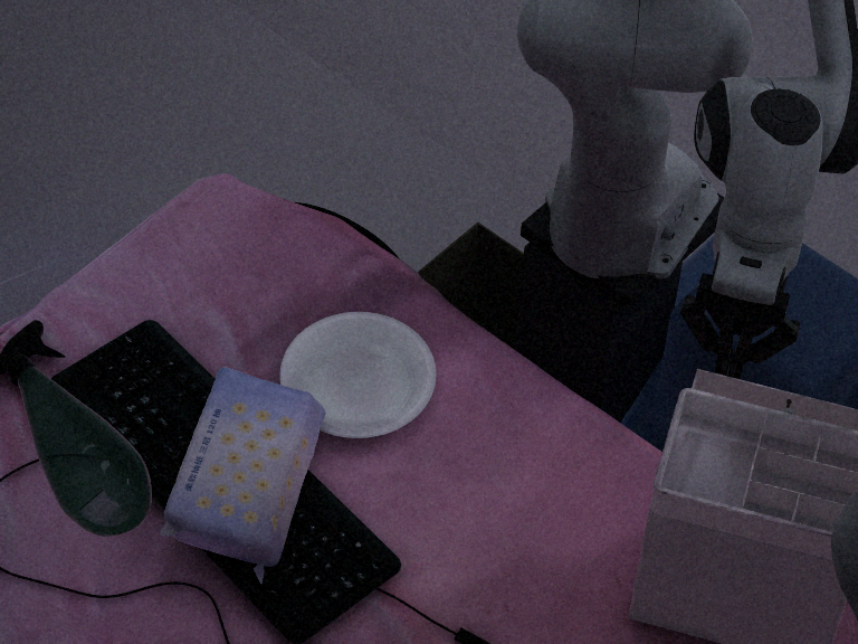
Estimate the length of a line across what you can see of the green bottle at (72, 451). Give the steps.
Real span ≈ 8.9 cm
Endpoints: (42, 467), (116, 430)
Span in pixels = √((116 - 42)² + (467 - 430)²) = 83 px
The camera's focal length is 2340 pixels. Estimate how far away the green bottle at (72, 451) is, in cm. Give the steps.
Depth = focal length · real span / span in pixels = 2340 · 8.9 / 83 = 250.9 cm
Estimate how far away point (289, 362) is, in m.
2.687
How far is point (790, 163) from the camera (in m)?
2.258
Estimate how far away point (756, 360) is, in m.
2.445
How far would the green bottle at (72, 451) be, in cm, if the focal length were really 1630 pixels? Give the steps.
Depth = focal length · real span / span in pixels = 1630 · 8.9 / 83 = 174.8 cm
